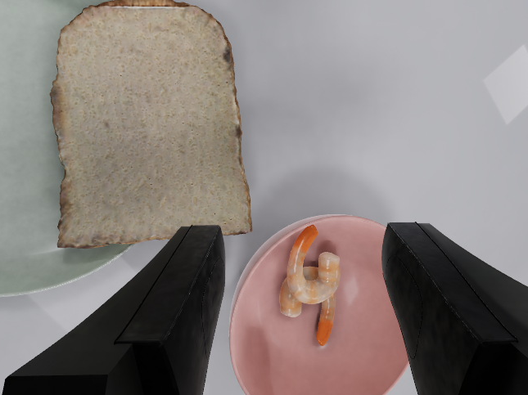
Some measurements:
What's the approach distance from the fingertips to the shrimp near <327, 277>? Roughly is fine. Approx. 4 inches.
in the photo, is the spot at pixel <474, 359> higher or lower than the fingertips In the photo, the spot at pixel <474, 359> appears lower than the fingertips.
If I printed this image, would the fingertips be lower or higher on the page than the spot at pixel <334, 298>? In the image, the fingertips appear higher than the spot at pixel <334, 298>.
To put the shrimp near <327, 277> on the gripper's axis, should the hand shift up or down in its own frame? For pointing at the shrimp near <327, 277>, the required vertical shift in the end effector's frame is down.
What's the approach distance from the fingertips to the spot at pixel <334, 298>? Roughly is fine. Approx. 4 inches.
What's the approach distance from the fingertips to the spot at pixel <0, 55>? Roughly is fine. Approx. 4 inches.
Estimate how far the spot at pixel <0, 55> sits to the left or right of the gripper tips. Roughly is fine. 7 inches left or so.
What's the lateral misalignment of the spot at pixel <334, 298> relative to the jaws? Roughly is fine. 1 inch right to line up with the spot at pixel <334, 298>.
